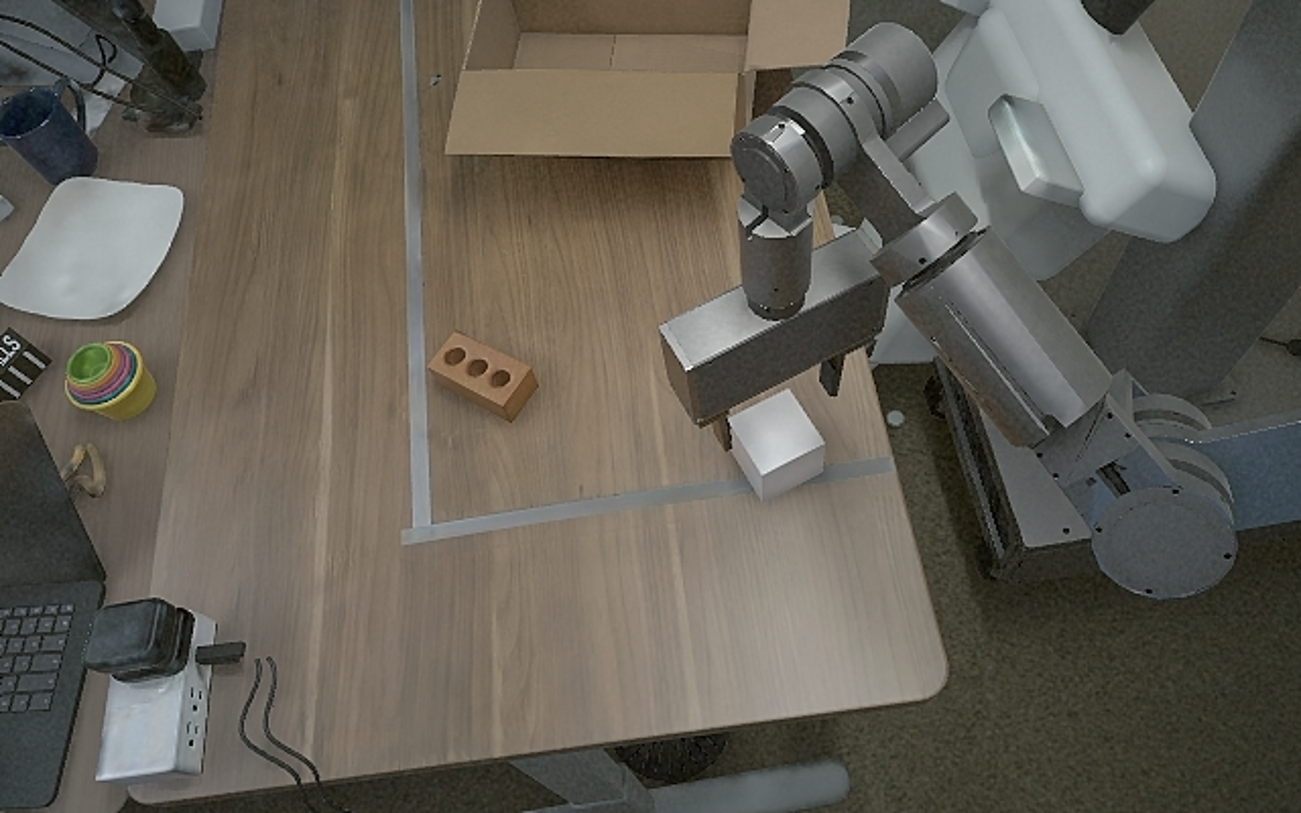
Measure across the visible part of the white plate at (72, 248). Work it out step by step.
Physical size ≈ 20.8 cm
Edges: (52, 316), (134, 182)
Size in the image = sqrt((134 - 52)^2 + (316 - 182)^2) = 157 px
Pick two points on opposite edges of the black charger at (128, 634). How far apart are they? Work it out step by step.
Physical size ≈ 5.9 cm
Edges: (123, 602), (135, 670)
Size in the image = sqrt((135 - 123)^2 + (670 - 602)^2) = 69 px
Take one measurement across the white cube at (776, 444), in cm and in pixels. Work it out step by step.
Physical size ≈ 8.9 cm
Edges: (756, 404), (797, 485)
Size in the image = sqrt((797 - 756)^2 + (485 - 404)^2) = 91 px
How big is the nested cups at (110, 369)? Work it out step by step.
Physical size ≈ 8.7 cm
Edges: (110, 341), (110, 418)
Size in the image = 418 - 341 = 77 px
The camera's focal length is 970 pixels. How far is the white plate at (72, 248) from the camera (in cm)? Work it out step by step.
Distance = focal length * physical size / size in the image = 970 * 20.8 / 157 = 128.5 cm
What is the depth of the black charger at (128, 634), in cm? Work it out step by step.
Distance = focal length * physical size / size in the image = 970 * 5.9 / 69 = 82.9 cm
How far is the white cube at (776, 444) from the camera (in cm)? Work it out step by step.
Distance = focal length * physical size / size in the image = 970 * 8.9 / 91 = 94.9 cm
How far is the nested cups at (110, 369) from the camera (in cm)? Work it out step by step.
Distance = focal length * physical size / size in the image = 970 * 8.7 / 77 = 109.6 cm
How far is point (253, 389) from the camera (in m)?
1.04
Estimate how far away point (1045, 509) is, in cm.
134.4
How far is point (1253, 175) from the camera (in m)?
0.99
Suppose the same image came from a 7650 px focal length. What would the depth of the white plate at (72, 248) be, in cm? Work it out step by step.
Distance = focal length * physical size / size in the image = 7650 * 20.8 / 157 = 1013.5 cm
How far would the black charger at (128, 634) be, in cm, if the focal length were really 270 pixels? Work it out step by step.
Distance = focal length * physical size / size in the image = 270 * 5.9 / 69 = 23.1 cm
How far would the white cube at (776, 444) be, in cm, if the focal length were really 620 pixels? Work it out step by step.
Distance = focal length * physical size / size in the image = 620 * 8.9 / 91 = 60.6 cm
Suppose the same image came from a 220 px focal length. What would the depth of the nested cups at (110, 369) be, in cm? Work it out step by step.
Distance = focal length * physical size / size in the image = 220 * 8.7 / 77 = 24.9 cm
